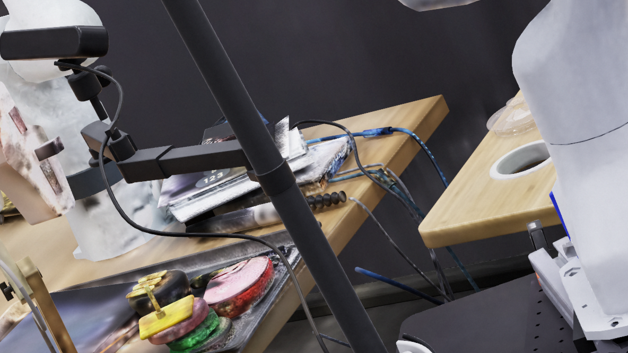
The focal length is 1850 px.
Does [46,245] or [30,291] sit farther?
[46,245]

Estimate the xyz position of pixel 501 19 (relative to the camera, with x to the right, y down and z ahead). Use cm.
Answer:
(35.4, -29.6, 348.9)

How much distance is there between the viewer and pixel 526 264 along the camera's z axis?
3.72m

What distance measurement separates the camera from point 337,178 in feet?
8.71

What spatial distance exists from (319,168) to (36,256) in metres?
0.55

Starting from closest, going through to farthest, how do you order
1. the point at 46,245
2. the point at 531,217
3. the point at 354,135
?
1. the point at 531,217
2. the point at 354,135
3. the point at 46,245

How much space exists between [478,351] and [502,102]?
181.5 cm

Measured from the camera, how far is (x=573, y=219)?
1.60m

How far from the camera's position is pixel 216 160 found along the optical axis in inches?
65.50

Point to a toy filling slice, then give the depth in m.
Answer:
(176, 329), 2.285 m

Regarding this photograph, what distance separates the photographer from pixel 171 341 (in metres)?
2.29

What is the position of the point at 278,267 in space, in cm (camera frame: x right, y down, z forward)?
(-4.7, 12.1, 244.9)

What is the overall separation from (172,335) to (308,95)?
5.030ft

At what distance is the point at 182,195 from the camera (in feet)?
8.92

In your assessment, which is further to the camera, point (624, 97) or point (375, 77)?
point (375, 77)

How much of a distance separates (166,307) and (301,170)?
426 mm

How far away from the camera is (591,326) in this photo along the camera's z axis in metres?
1.58

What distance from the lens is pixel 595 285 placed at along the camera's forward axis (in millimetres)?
1571
